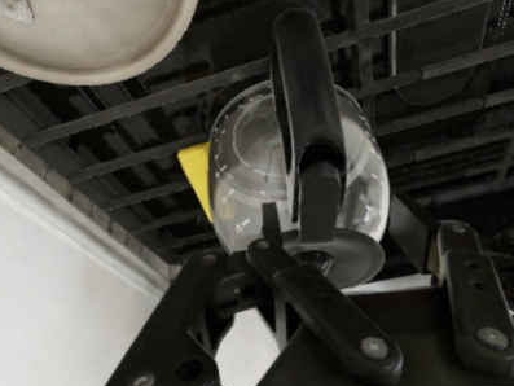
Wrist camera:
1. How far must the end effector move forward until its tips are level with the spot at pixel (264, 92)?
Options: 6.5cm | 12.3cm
12.3cm
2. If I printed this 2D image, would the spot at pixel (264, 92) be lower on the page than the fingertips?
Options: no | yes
no
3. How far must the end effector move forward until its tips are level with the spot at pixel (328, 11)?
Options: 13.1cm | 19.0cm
19.0cm
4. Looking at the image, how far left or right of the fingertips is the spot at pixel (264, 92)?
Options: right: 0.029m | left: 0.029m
left: 0.029m
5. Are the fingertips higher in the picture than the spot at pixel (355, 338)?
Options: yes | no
yes
